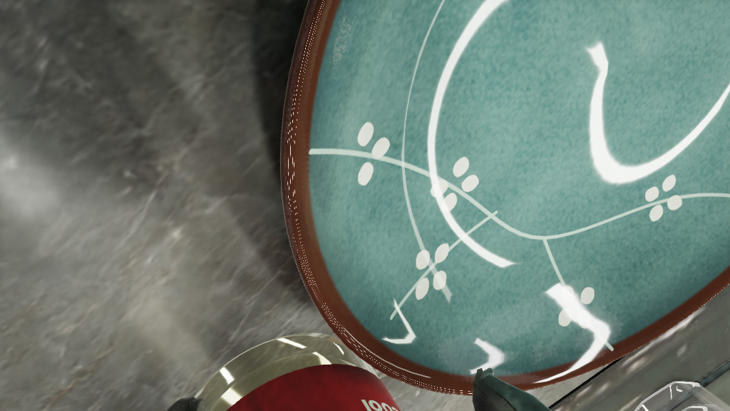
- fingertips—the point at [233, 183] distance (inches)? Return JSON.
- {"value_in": 2.6}
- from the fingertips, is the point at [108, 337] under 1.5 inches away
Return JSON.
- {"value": false}
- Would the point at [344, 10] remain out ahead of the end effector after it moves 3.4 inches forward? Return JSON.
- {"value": false}
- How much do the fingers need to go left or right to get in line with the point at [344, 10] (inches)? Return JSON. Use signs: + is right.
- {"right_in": 0.2}
